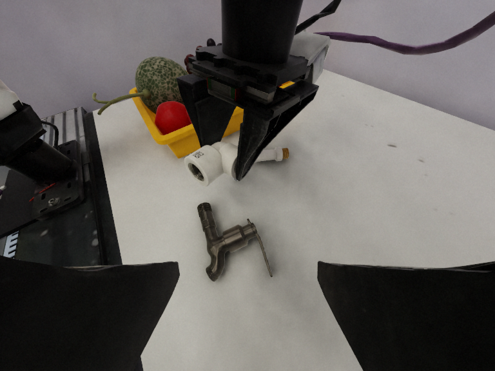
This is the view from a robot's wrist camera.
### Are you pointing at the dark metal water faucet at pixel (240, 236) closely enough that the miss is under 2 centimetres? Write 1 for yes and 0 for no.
0

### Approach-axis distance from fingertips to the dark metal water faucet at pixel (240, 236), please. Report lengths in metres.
0.094 metres

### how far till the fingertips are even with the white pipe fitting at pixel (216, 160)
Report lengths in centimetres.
8.4 centimetres

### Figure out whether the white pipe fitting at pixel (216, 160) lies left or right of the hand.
left

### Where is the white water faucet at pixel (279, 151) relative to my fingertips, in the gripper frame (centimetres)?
5.8 centimetres right / 4.5 centimetres up / 21.8 centimetres forward

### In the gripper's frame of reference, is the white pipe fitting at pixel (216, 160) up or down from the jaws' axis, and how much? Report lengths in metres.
0.047 metres up

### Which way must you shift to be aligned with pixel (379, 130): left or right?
right

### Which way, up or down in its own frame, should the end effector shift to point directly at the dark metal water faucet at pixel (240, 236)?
down

